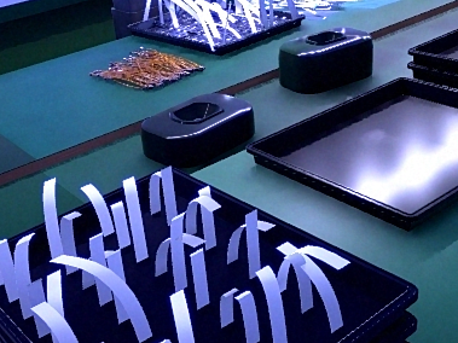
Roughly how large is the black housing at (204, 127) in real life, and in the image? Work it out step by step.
Real size ≈ 22.6 cm
Endpoints: (144, 154), (252, 106)
Apparent size = √((252 − 144)² + (154 − 106)²) = 118 px
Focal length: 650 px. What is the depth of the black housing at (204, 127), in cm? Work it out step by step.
Depth = focal length × real size / apparent size = 650 × 22.6 / 118 = 124.5 cm
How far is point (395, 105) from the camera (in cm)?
126.3
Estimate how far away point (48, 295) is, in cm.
67.9
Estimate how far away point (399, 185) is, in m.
0.997
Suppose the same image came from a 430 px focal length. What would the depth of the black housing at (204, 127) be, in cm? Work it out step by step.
Depth = focal length × real size / apparent size = 430 × 22.6 / 118 = 82.4 cm
